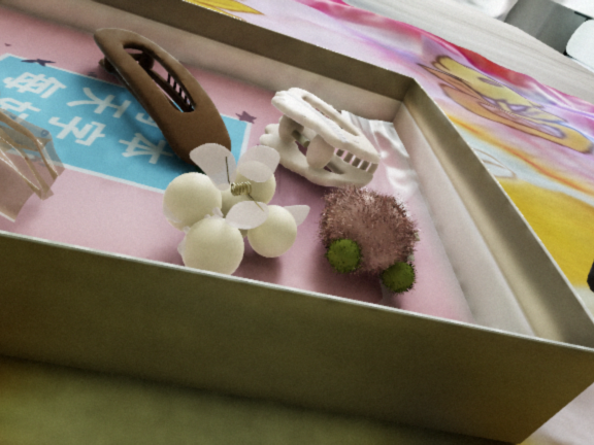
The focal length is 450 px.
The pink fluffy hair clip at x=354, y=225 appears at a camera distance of 161 mm.
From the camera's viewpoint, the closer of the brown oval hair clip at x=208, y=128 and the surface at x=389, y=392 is the surface at x=389, y=392.
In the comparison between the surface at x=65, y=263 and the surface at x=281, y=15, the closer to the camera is the surface at x=65, y=263.
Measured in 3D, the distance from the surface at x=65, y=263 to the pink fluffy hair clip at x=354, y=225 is 97 mm.
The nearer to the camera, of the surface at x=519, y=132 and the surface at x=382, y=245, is the surface at x=382, y=245.
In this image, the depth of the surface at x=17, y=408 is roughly 100 mm.
